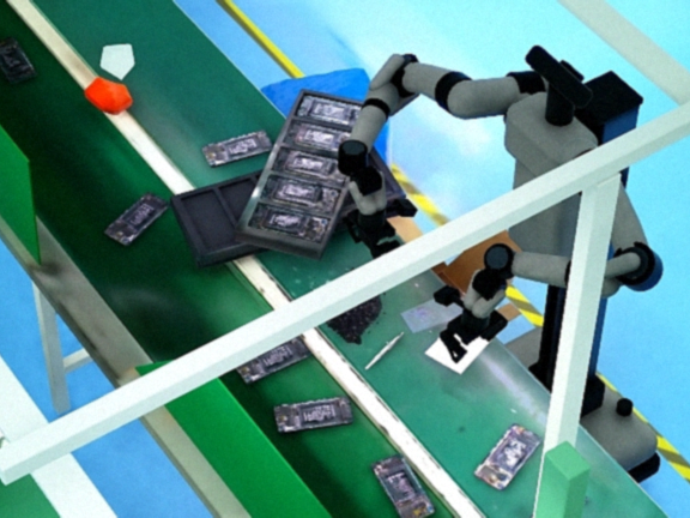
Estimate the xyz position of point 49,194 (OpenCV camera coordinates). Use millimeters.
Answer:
(-707, -153, 4584)

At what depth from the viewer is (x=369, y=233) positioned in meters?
4.16

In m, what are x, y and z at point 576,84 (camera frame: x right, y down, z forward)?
(0.468, -0.352, 3.879)

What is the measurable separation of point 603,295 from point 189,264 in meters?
1.09

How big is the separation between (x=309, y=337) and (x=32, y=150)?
915mm

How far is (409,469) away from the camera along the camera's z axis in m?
4.04

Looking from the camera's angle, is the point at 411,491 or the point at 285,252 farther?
the point at 285,252

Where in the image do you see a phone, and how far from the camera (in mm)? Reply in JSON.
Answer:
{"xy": [498, 463], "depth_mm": 4035}

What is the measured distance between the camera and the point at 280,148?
455.4cm

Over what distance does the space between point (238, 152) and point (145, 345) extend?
2.045ft

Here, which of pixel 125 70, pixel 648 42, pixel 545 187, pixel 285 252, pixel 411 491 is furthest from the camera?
pixel 125 70

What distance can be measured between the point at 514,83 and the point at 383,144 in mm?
1220

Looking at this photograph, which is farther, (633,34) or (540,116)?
(540,116)

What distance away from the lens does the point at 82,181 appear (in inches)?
181.69

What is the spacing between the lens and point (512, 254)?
3.87 meters

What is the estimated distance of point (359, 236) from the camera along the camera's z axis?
13.723 ft

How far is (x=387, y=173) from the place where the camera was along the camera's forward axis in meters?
4.54

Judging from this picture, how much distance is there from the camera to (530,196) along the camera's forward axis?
9.428ft

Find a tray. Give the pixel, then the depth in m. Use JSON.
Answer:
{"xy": [280, 242], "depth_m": 4.336}
